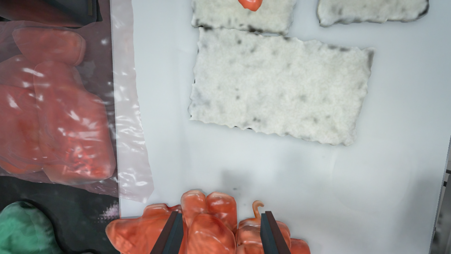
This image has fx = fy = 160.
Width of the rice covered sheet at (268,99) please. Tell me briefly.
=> The rice covered sheet at (268,99) is roughly 104 millimetres across.
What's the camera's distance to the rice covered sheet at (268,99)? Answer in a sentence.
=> The distance between the camera and the rice covered sheet at (268,99) comes out to 177 millimetres.
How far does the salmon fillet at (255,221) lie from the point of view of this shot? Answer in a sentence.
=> The salmon fillet at (255,221) appears at a camera distance of 192 millimetres.
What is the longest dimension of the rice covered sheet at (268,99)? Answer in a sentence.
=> The true length of the rice covered sheet at (268,99), not its pixel size, is 191 millimetres.
